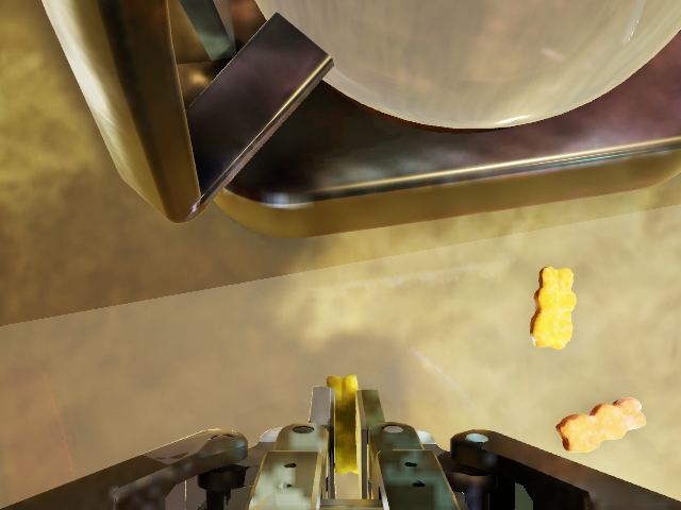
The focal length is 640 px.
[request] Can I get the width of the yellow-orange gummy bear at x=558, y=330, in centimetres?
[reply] Something like 1.3 centimetres.
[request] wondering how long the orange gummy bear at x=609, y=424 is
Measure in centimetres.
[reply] Around 2.8 centimetres long.
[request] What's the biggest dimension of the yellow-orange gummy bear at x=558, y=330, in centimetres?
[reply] I make the yellow-orange gummy bear at x=558, y=330 about 2.8 centimetres.
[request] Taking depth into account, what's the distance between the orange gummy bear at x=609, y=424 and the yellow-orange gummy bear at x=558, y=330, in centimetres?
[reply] Around 3.5 centimetres, point to point.
